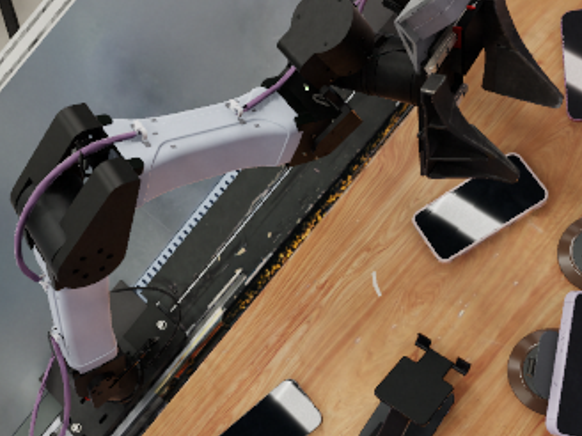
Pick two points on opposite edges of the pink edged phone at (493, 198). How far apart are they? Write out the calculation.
Real span ≈ 14.9 cm
Edge pixels: (424, 242), (534, 173)
Apparent span = √((534 − 424)² + (242 − 173)²) = 130 px
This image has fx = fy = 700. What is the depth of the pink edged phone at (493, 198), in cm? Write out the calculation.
Depth = focal length × real span ÷ apparent span = 700 × 14.9 ÷ 130 = 80.2 cm
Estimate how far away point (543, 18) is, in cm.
86.7
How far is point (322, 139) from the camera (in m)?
0.657
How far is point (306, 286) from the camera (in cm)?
88.2
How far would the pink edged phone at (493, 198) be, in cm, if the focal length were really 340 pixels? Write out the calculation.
Depth = focal length × real span ÷ apparent span = 340 × 14.9 ÷ 130 = 39.0 cm
